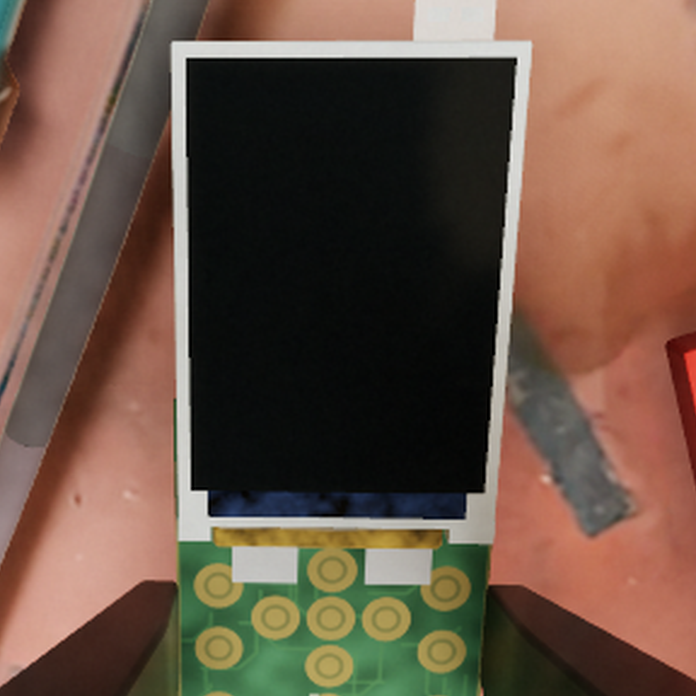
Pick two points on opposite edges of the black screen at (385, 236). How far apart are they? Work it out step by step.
Actual size: about 3.2 cm
Endpoints: (174, 236), (516, 236)
Apparent size = 516 - 174 = 342 px
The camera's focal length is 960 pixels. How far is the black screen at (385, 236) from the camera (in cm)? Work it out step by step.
Distance from the camera = focal length * actual size / apparent size = 960 * 3.2 / 342 = 9.0 cm
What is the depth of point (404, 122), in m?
0.09
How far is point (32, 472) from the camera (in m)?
0.12
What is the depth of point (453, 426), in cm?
9.4
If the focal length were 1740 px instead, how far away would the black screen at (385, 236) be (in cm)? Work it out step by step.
Distance from the camera = focal length * actual size / apparent size = 1740 * 3.2 / 342 = 16.3 cm
